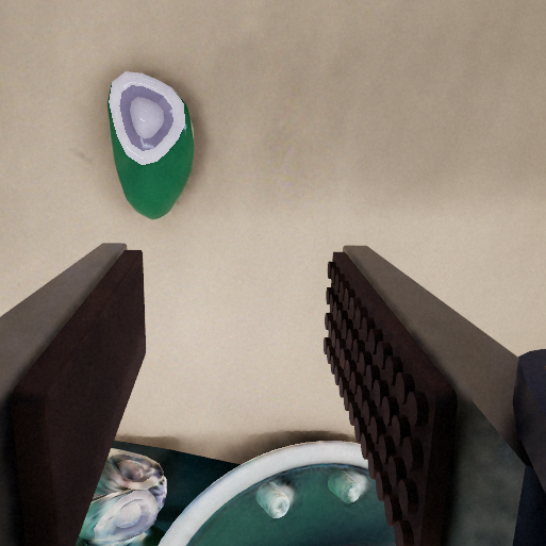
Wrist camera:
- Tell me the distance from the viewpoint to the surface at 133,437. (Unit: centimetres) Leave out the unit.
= 21.1
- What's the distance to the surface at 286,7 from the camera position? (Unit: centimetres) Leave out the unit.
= 14.3
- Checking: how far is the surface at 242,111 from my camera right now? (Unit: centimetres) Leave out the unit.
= 15.5
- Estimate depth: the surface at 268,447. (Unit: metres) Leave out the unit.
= 0.222
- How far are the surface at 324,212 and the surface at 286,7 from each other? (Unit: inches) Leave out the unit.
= 2.4
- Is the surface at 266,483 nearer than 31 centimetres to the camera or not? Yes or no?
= Yes.
